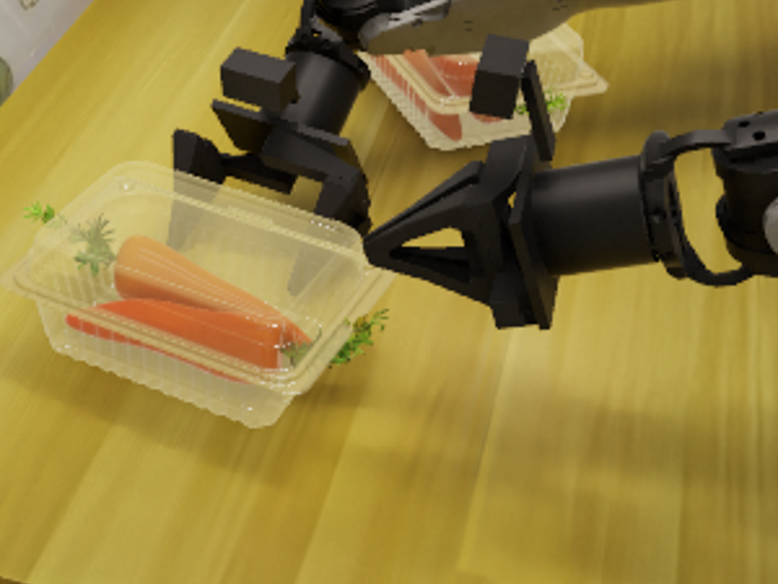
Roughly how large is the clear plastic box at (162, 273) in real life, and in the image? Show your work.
Actual span ≈ 19.6 cm
Edge pixels: (42, 226), (344, 344)
Span in the image = sqrt((344 - 42)^2 + (344 - 226)^2) = 324 px
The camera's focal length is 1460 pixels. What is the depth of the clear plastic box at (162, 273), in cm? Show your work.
Depth = focal length * actual span / span in the image = 1460 * 19.6 / 324 = 88.3 cm
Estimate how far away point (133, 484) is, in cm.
82.2
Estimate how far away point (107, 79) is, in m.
1.208
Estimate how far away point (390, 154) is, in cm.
111.6
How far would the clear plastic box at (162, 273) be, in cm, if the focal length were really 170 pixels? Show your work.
Depth = focal length * actual span / span in the image = 170 * 19.6 / 324 = 10.3 cm
